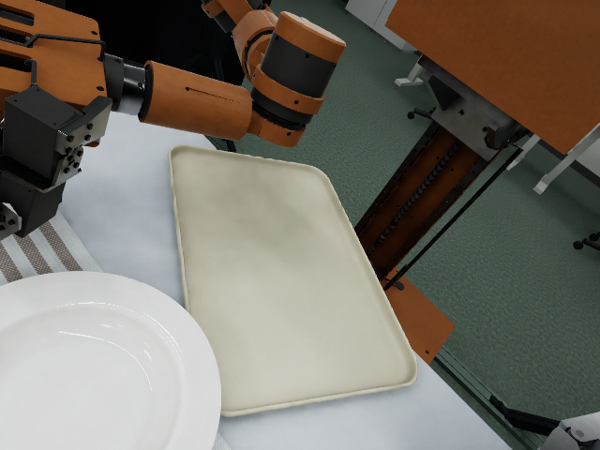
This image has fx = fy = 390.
(1) I need the actual distance from the beige tray seen at 292,289 to the spot at 50,187, not the on-screen one.
Solution: ~294 millimeters
(2) the spot at 224,40 vs the beige tray seen at 292,289, which is further away
Solution: The spot at 224,40
(3) Kindly provide the distance between the spot at 97,76 and the spot at 205,190.
Solution: ~260 millimeters
